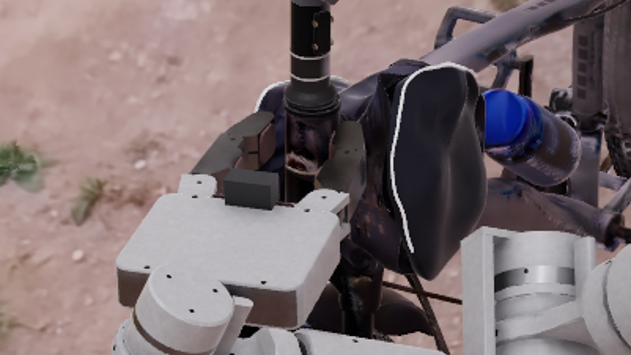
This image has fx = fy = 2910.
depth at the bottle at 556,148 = 2.89 metres
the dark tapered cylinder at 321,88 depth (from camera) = 2.48 metres
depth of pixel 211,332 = 2.06 metres
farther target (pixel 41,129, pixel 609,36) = Pixel 41,129
